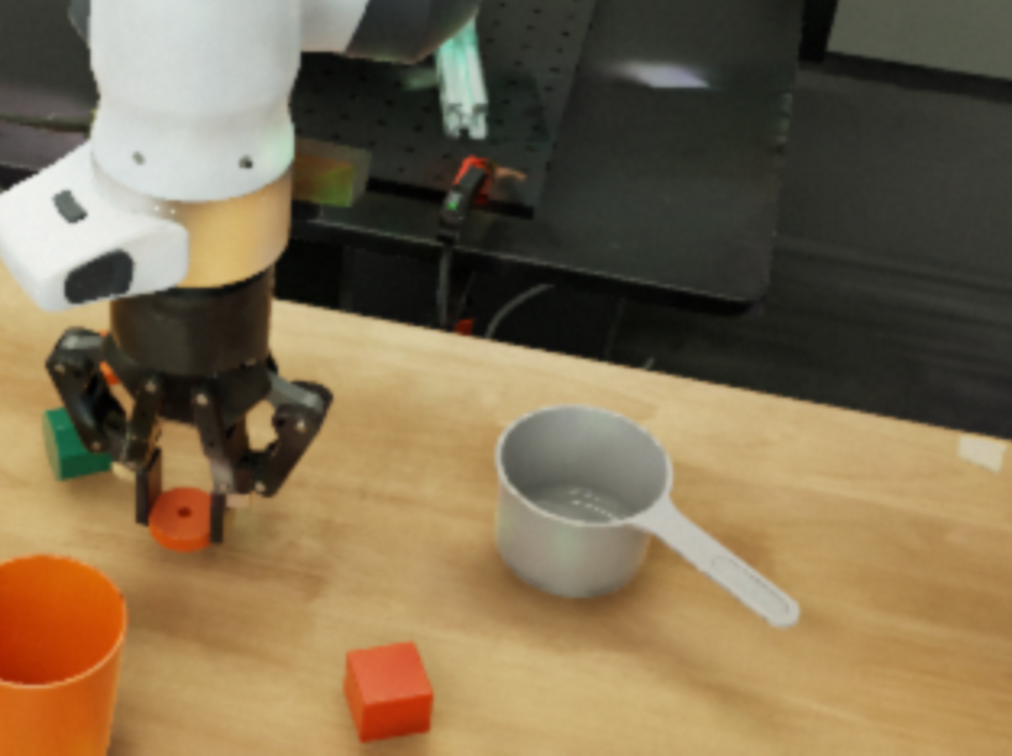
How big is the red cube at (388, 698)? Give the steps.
Physical size: about 4.1 cm
Edges: (380, 646), (395, 736)
Size in pixels = sqrt((395 - 380)^2 + (736 - 646)^2) = 91 px
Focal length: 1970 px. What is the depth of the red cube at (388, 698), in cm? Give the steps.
Distance from the camera = focal length * physical size / size in pixels = 1970 * 4.1 / 91 = 88.8 cm
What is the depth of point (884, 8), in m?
2.607
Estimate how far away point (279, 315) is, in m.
1.143
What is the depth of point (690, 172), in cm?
130.1
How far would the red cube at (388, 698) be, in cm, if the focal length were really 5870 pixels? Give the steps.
Distance from the camera = focal length * physical size / size in pixels = 5870 * 4.1 / 91 = 264.5 cm
